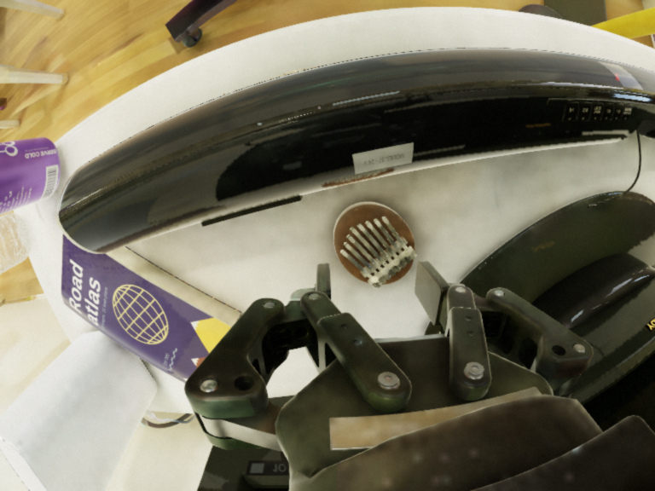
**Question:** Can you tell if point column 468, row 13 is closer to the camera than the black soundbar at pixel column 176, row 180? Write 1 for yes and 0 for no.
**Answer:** 0

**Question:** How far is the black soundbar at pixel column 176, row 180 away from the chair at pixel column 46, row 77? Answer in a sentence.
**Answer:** It comes to 1.23 metres.

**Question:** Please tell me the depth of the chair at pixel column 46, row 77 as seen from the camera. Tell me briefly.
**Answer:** Estimated at 0.57 metres.

